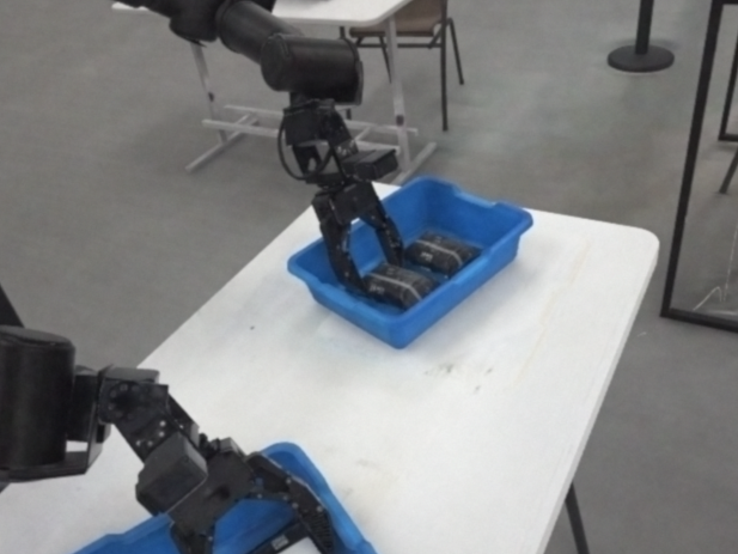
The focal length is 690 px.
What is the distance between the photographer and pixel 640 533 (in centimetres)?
148.8

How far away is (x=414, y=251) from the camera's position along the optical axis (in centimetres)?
108.7

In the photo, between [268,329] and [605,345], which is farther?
[268,329]

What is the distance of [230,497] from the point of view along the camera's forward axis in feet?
2.065

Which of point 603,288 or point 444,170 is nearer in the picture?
point 603,288

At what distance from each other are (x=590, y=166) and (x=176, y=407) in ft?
7.820

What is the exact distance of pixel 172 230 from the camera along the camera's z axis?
277.4cm

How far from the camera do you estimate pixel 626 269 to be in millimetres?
1031

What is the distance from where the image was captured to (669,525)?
1.492m

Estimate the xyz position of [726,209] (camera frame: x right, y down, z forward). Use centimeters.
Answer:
(125.2, -23.4, 238.7)

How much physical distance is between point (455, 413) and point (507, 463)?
97mm

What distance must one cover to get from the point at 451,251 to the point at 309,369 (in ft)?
0.937

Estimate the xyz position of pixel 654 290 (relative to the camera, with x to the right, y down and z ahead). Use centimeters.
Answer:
(88.1, 4.1, 210.7)

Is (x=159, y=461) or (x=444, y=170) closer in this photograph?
(x=159, y=461)

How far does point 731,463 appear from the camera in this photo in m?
1.592

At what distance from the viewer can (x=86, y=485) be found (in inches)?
33.18

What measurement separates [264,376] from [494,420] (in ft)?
1.048
